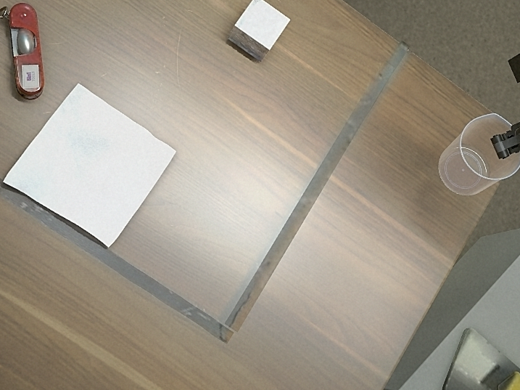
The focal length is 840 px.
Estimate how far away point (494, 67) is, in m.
2.219
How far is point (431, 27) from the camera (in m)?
2.190
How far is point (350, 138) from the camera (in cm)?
112.5
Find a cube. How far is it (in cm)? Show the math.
Pixel: (258, 31)
Edge pixels: (243, 49), (273, 7)
Size in the image = √((273 - 243)² + (49 - 7)²) = 52 px
Actual size ≈ 7.0 cm
Distance from the camera = focal length · actual size / size in the image = 840 · 7.0 / 52 = 113.1 cm
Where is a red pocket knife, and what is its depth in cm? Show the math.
Pixel: (24, 32)
Edge pixels: (0, 8), (44, 81)
Size in the image = √((44 - 0)² + (81 - 8)²) = 85 px
Actual size ≈ 10.7 cm
Distance from the camera = focal length · actual size / size in the image = 840 · 10.7 / 85 = 105.7 cm
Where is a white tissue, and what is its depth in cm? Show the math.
Pixel: (98, 182)
Edge pixels: (40, 131), (142, 201)
Size in the image = √((142 - 40)² + (201 - 131)²) = 124 px
Actual size ≈ 14.8 cm
Distance from the camera = focal length · actual size / size in the image = 840 · 14.8 / 124 = 100.3 cm
